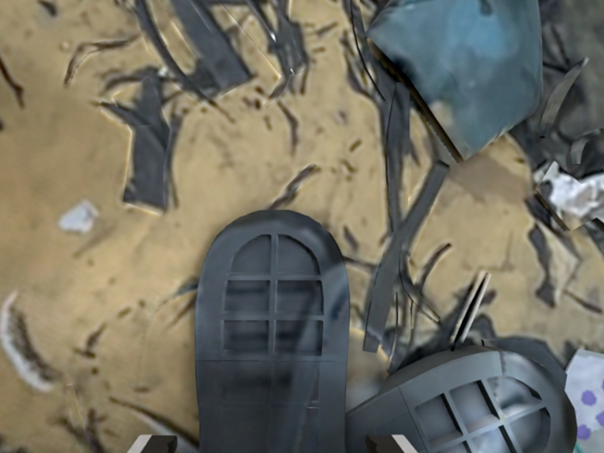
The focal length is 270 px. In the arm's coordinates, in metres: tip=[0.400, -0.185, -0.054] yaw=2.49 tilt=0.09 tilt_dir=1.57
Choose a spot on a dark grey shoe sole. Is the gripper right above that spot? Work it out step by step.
Dark grey shoe sole: at (279, 439)
Going straight down, the gripper lands at: (269, 431)
Error right in the picture ~ 0.004 m
Error up in the picture ~ -0.004 m
Picture right, in the arm's axes = (cos(yaw), sin(yaw)) = (cos(2.49), sin(2.49)) = (-0.795, 0.606)
Picture up, in the arm's axes = (-sin(yaw), cos(yaw)) = (-0.606, -0.795)
Move = error right * picture right + error up * picture up = 0.004 * (-0.795, 0.606) + (-0.004) * (-0.606, -0.795) = (-0.001, 0.006) m
Target = tip + move = (0.400, -0.185) + (-0.001, 0.006) = (0.399, -0.179) m
Length of the move = sqrt((-0.001)**2 + 0.006**2) = 0.006 m
Lined up (within 0.02 m)? 0.006 < 0.02, so yes
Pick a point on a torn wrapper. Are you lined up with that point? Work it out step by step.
Torn wrapper: at (570, 211)
Going straight down, the gripper lands at: (269, 431)
Error right in the picture ~ 0.168 m
Error up in the picture ~ 0.105 m
Picture right, in the arm's axes = (cos(yaw), sin(yaw)) = (cos(2.49), sin(2.49)) = (-0.795, 0.606)
Picture up, in the arm's axes = (-sin(yaw), cos(yaw)) = (-0.606, -0.795)
Move = error right * picture right + error up * picture up = 0.168 * (-0.795, 0.606) + 0.105 * (-0.606, -0.795) = (-0.197, 0.018) m
Target = tip + move = (0.400, -0.185) + (-0.197, 0.018) = (0.203, -0.167) m
Length of the move = sqrt((-0.197)**2 + 0.018**2) = 0.198 m
Lined up (within 0.02 m)? 0.198 >= 0.02, so no
